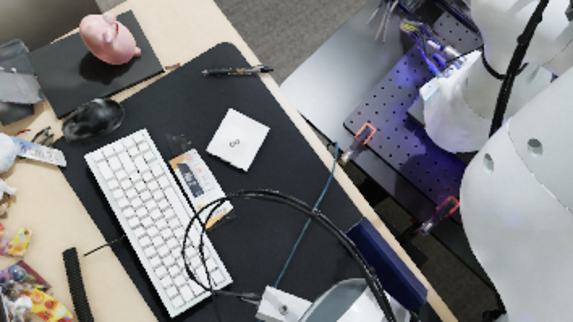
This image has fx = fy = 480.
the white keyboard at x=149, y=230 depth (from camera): 804 millimeters
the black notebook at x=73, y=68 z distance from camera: 901 millimeters
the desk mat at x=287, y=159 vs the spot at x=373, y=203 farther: the spot at x=373, y=203
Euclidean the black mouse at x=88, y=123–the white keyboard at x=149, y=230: 227 millimeters
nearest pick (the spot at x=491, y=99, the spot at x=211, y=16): the spot at x=491, y=99
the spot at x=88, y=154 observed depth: 834 millimeters
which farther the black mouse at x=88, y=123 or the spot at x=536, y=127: the black mouse at x=88, y=123
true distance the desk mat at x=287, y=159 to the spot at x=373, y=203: 551 millimeters
